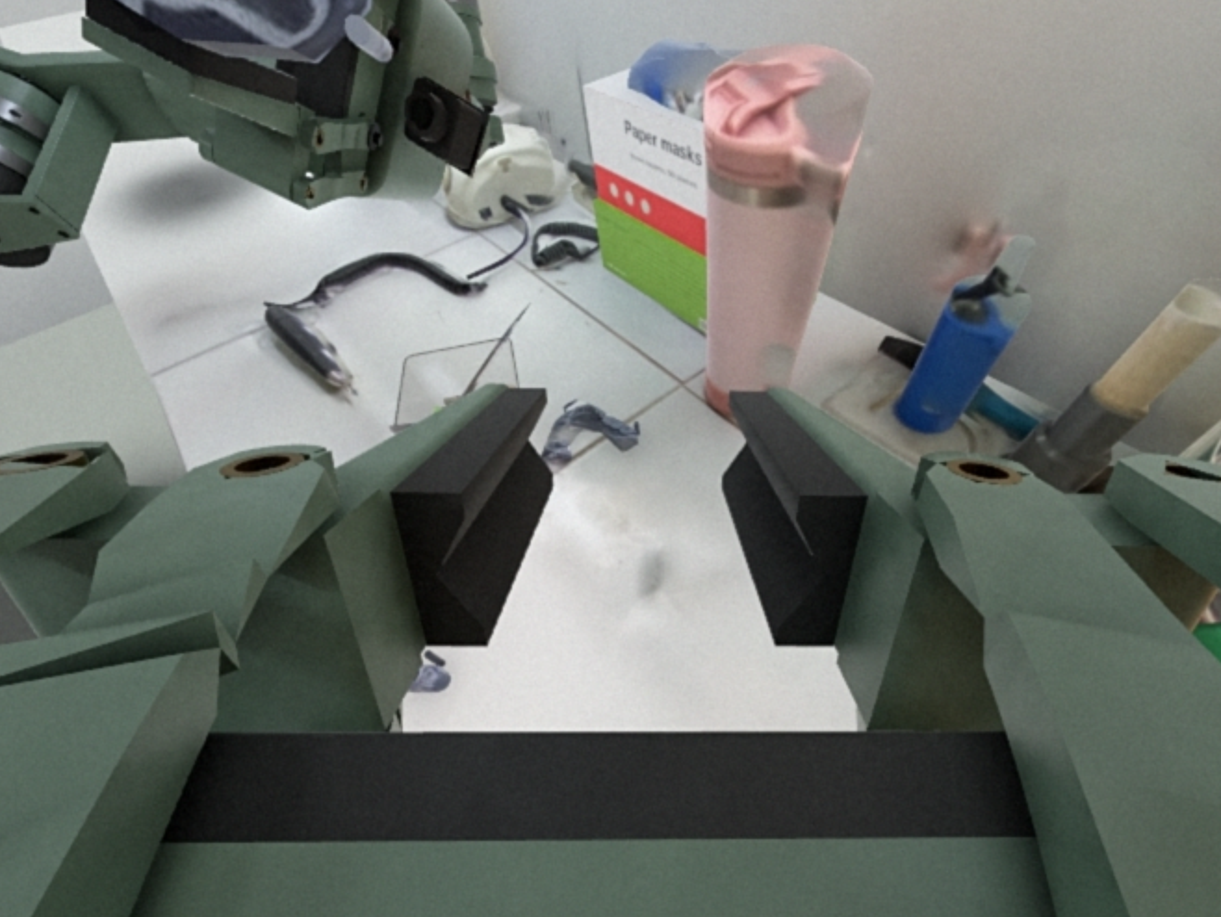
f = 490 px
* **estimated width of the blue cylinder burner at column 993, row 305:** 0.05 m
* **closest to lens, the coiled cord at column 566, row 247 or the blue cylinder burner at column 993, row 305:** The blue cylinder burner
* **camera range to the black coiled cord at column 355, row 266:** 0.59 m
